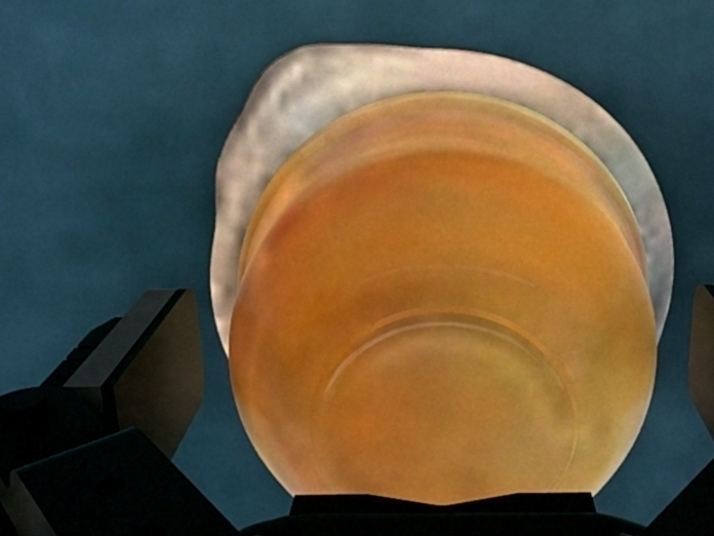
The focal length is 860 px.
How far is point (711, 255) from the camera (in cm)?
16.7
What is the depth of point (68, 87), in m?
0.16
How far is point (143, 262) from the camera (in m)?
0.17
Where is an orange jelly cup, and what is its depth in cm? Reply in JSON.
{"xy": [373, 333], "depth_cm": 11.5}
